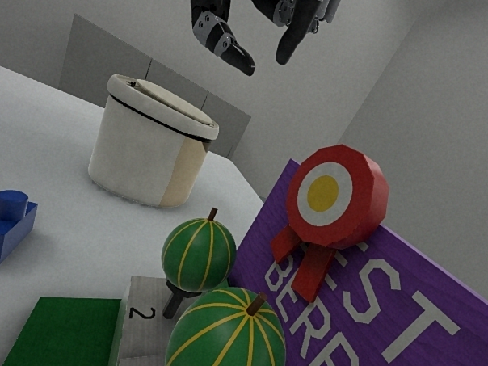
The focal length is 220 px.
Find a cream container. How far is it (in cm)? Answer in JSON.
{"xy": [132, 154], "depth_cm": 24.7}
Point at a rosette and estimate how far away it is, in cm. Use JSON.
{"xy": [347, 197], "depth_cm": 7.6}
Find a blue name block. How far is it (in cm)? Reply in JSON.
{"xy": [6, 232], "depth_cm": 13.6}
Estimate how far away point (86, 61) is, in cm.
131.0
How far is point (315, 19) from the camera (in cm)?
17.4
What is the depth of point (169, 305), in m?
0.129
